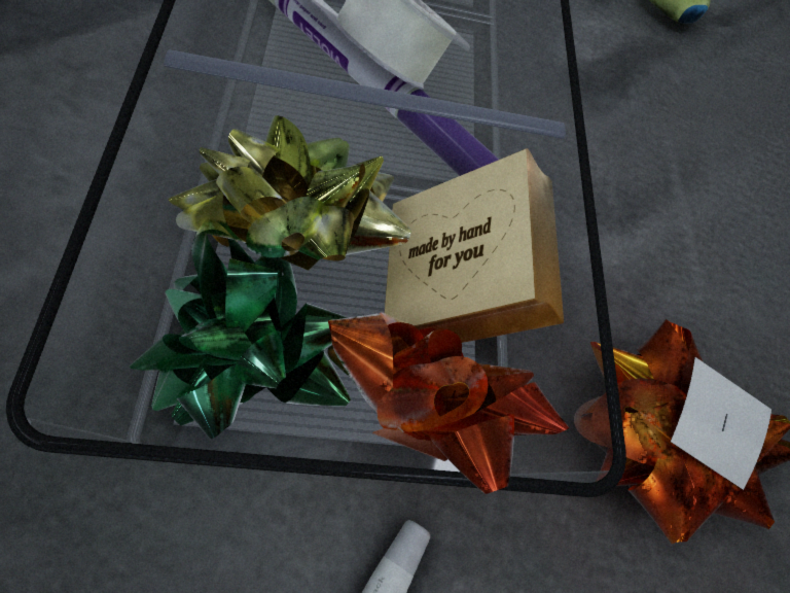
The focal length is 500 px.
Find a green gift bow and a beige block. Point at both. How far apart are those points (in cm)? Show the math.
Green gift bow: at (201, 368), depth ≈ 13.4 cm
Beige block: at (477, 234), depth ≈ 14.8 cm
Difference across the image ≈ 8.5 cm
Depth difference = 14.8 - 13.4 = 1.4 cm
Distance = √(difference across the image² + depth difference²) = √(8.5² + 1.4²) = 8.6 cm
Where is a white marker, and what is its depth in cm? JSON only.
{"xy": [403, 552], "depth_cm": 13.8}
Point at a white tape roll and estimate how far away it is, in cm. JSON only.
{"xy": [419, 28], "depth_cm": 18.3}
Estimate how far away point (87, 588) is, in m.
0.13
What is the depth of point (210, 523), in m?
0.14
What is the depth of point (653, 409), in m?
0.14
